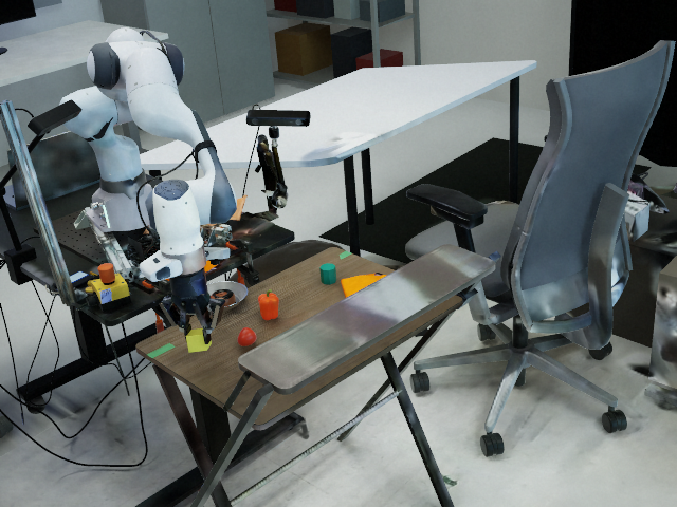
Depth-wise, of the yellow emergency stop box seen at column 117, row 296 and pixel column 606, row 371, the nearer is the yellow emergency stop box seen at column 117, row 296.
Of the yellow block seen at column 195, row 343 and the grey office chair seen at column 601, row 133, the one farther from the camera is the grey office chair.
Looking through the camera, the bell pepper seen at column 269, row 305 is about 2.1 meters away.
Given pixel column 187, row 461 and pixel column 597, row 76, the farther one from the lens is pixel column 187, row 461.
